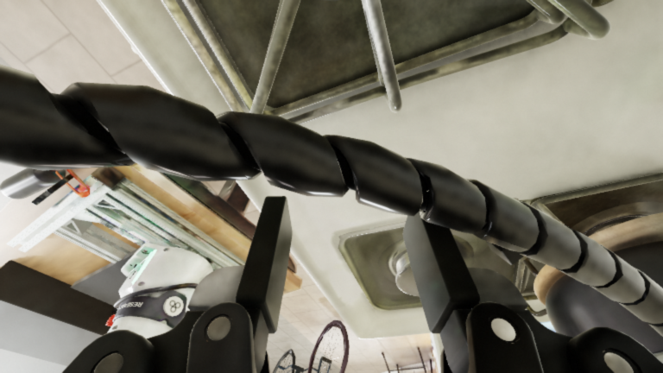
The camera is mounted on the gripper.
Does the TCP fall short of the spot at [639, 9] after 270 millimetres along its heading? -> Nope
how far do the fingers have to go forward to get to the grate near [593, 21]
(in mm) Just the number. -> 65
I'm aiming for the grate near [593, 21]: left or right from here? -> right
How far left or right of the fingertips is the spot at [194, 66], in mm? Just the number. Use signs: + is right. -> -108
From the wrist camera view, how far is the spot at [630, 157] from the fingertips, in mm? Just the number. -> 301
Left of the end effector or right of it, where's the spot at [639, 9]? -> right
